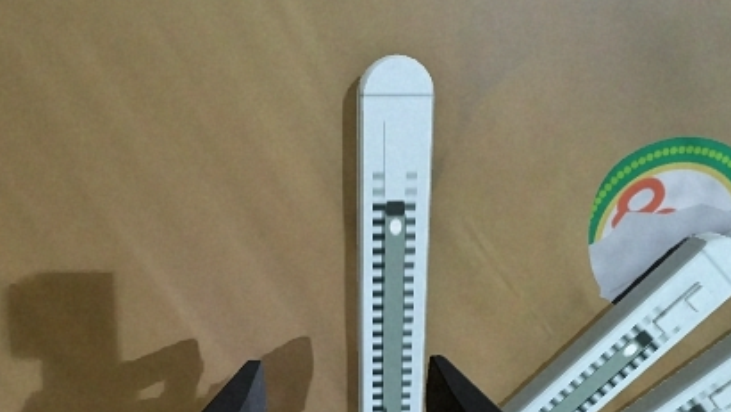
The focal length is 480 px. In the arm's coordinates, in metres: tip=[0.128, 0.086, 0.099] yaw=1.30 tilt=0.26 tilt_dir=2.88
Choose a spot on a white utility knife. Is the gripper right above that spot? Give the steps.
White utility knife: pixel (398, 327)
Going straight down, the gripper lands at: (342, 283)
Offset right in the image ≈ 0.019 m
Offset up in the image ≈ -0.012 m
Image right, in the arm's axes = (cos(yaw), sin(yaw)) = (cos(1.30), sin(1.30)) = (0.267, 0.964)
Image up, in the arm's axes = (-sin(yaw), cos(yaw)) = (-0.964, 0.267)
Move = offset right × image right + offset up × image up = 0.019 × (0.267, 0.964) + (-0.012) × (-0.964, 0.267) = (0.017, 0.015) m
Goal = tip + move = (0.128, 0.086) + (0.017, 0.015) = (0.145, 0.101) m
Length of the move = √(0.017² + 0.015²) = 0.023 m
Lined up (within 0.02 m)? 0.023 ≥ 0.02, so no
